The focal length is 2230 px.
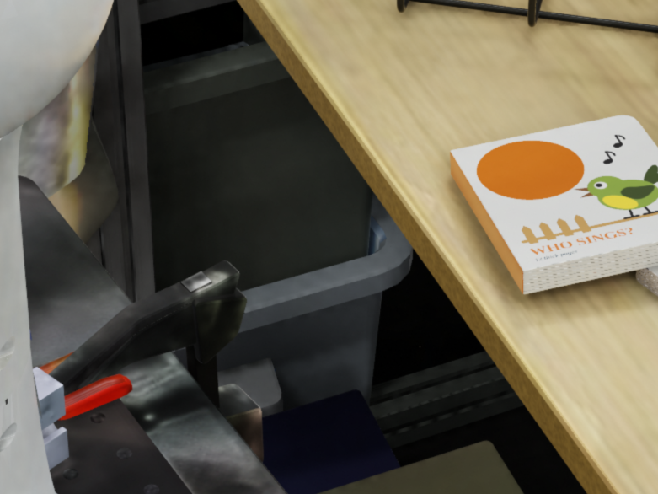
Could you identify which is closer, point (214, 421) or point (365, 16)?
point (214, 421)

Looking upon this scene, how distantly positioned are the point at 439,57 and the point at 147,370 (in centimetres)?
22.4

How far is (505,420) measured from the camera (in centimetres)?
198.3

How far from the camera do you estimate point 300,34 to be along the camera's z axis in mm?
1116

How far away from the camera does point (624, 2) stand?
3.737 ft

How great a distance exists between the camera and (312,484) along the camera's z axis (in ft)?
5.610

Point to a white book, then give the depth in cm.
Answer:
(533, 217), 97.4 cm

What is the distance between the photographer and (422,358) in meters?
2.044

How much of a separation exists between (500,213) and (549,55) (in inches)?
5.99

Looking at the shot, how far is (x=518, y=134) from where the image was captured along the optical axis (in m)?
1.053

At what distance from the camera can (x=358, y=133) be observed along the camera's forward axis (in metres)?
1.054

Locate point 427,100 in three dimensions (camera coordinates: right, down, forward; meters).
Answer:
(0.047, -0.070, 1.074)

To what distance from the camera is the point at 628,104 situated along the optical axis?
107.2cm

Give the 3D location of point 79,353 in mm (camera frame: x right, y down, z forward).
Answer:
(-108, 46, 960)

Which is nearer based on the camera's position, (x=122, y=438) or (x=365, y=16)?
(x=122, y=438)

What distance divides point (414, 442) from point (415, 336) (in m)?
0.139

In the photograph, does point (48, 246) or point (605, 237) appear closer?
point (605, 237)

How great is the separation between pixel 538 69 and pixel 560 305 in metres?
0.174
